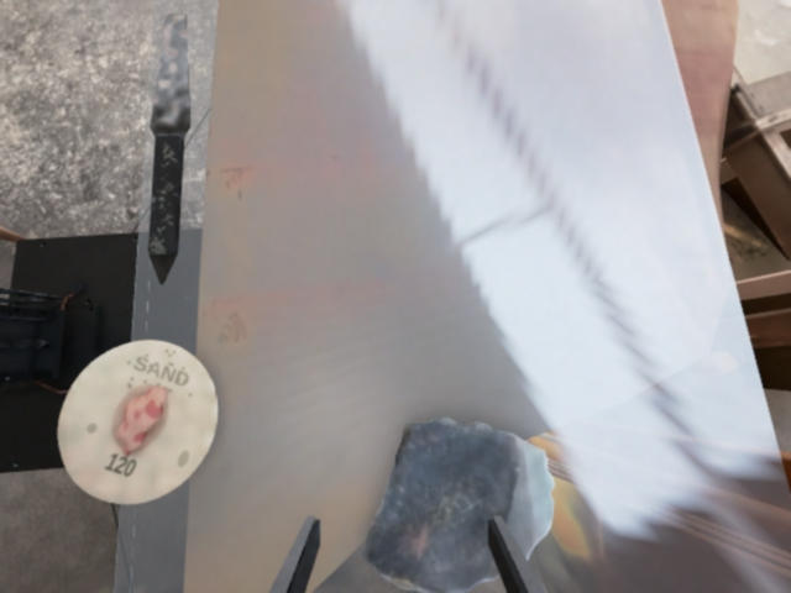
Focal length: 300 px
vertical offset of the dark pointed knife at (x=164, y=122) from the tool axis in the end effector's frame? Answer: 0.240 m up
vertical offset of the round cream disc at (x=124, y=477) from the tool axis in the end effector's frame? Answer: 0.011 m up
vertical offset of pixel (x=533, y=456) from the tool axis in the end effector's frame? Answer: 0.021 m up
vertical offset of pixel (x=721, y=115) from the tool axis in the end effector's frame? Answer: 0.259 m up
